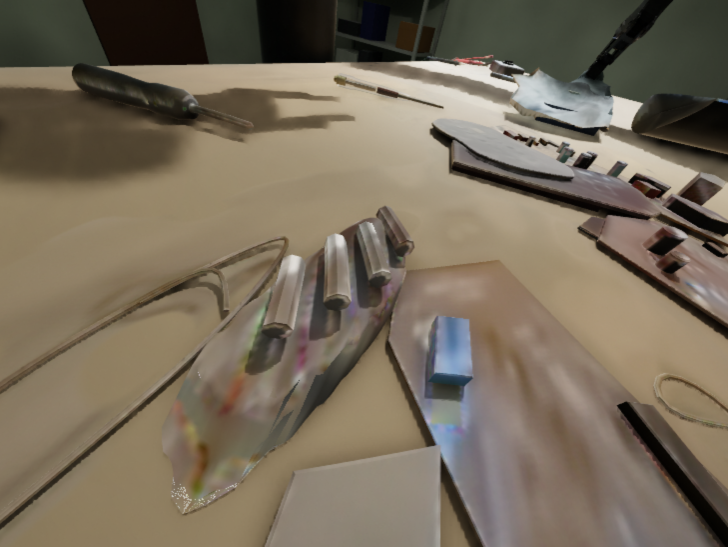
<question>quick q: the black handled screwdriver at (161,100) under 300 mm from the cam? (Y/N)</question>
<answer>Y.</answer>
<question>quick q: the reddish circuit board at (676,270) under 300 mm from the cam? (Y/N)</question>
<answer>Y.</answer>
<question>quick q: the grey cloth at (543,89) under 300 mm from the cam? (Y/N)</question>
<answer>N.</answer>
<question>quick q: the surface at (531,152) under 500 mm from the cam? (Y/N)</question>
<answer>Y.</answer>
